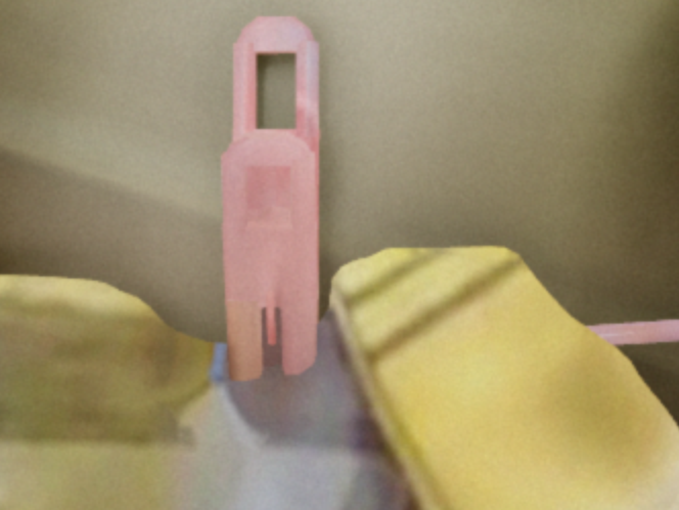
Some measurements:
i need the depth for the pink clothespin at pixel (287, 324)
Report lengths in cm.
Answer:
Approx. 23.7 centimeters
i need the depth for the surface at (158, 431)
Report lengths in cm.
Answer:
Approx. 23.9 centimeters
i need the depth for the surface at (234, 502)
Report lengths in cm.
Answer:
Approx. 23.8 centimeters
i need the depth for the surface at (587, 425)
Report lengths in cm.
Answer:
Approx. 23.4 centimeters
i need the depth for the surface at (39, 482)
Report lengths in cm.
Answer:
Approx. 23.8 centimeters
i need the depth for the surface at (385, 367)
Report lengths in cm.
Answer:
Approx. 23.5 centimeters
